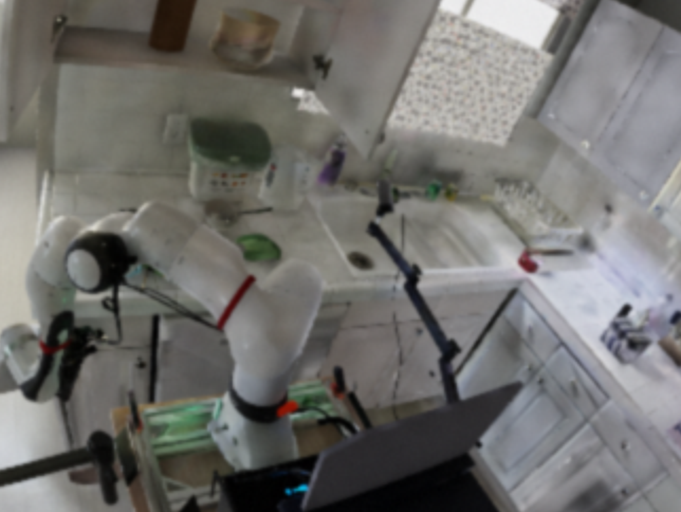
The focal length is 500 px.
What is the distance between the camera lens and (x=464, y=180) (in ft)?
7.700

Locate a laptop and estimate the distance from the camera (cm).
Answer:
[390, 502], 74.8 cm

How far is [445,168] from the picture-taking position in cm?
223.8

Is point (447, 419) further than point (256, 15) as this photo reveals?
No

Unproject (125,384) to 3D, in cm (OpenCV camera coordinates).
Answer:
(-67.9, 39.1, 142.5)

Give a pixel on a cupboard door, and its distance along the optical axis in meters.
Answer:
(643, 195), 1.721 meters

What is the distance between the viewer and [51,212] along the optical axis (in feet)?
4.396

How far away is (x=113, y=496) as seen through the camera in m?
0.804

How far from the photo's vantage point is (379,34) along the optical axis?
109.9cm

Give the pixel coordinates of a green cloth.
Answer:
[263, 244]

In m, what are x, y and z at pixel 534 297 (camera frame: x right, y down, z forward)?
(0.779, 0.167, 1.895)

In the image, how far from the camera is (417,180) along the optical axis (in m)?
2.225

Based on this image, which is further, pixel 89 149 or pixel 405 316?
pixel 405 316

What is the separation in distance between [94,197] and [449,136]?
1.468 metres

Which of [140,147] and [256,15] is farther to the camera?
[140,147]

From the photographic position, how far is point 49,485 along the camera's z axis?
1518 mm

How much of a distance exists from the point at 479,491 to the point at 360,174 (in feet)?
4.863

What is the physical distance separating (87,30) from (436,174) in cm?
159.3

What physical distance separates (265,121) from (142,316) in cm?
82.4

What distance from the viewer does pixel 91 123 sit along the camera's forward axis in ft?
4.769
